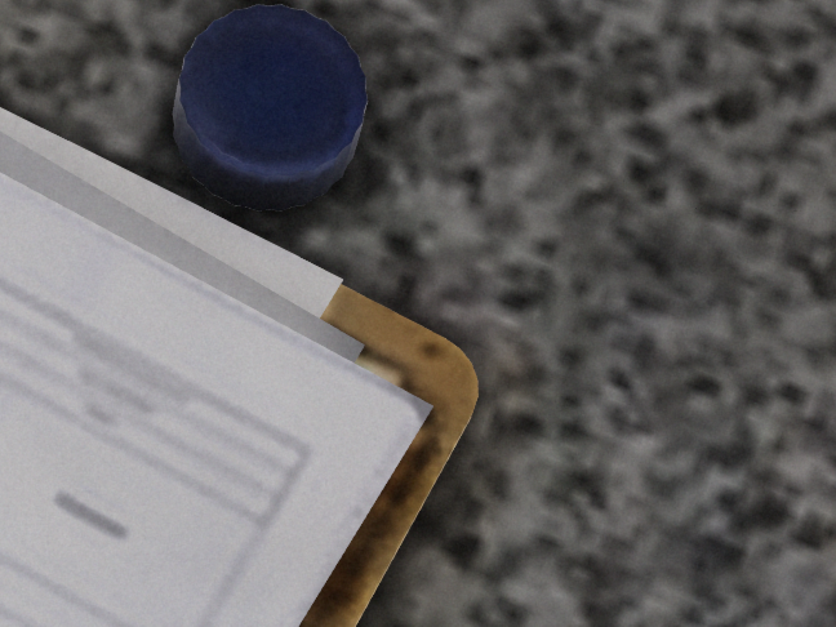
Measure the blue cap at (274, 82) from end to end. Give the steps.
Real size ≈ 2.8 cm
Opposite edges: (244, 206), (293, 9)
Size in the image = sqrt((293 - 244)^2 + (206 - 9)^2) = 203 px
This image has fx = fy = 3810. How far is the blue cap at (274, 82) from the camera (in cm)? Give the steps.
Distance = focal length * real size / size in the image = 3810 * 2.8 / 203 = 52.6 cm
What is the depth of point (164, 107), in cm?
52.9
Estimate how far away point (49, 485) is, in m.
0.487
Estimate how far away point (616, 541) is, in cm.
50.6
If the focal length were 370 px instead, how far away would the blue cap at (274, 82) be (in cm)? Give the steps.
Distance = focal length * real size / size in the image = 370 * 2.8 / 203 = 5.1 cm
